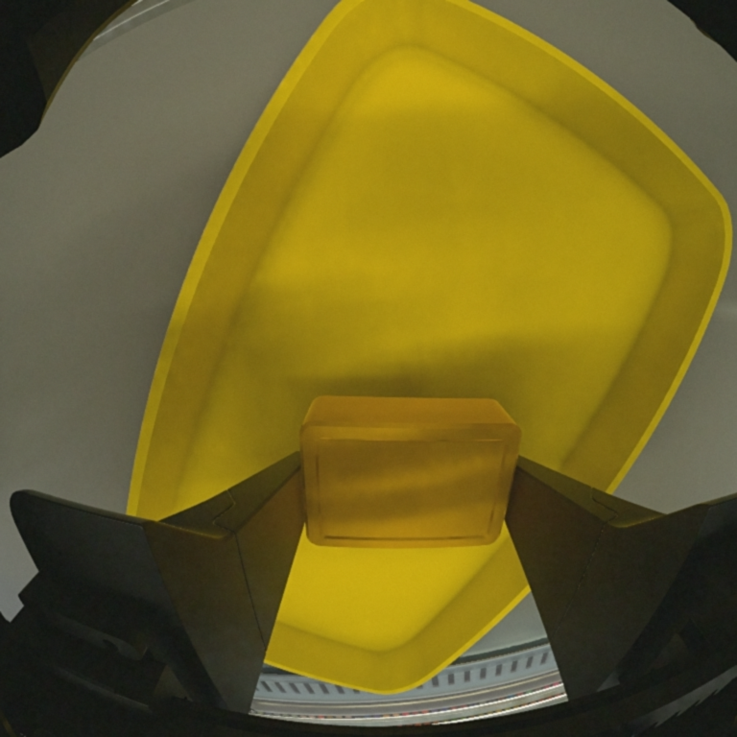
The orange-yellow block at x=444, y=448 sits nine centimetres from the camera.
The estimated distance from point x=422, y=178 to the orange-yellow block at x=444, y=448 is eight centimetres.
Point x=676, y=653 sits three centimetres from the camera.
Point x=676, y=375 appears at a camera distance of ten centimetres.
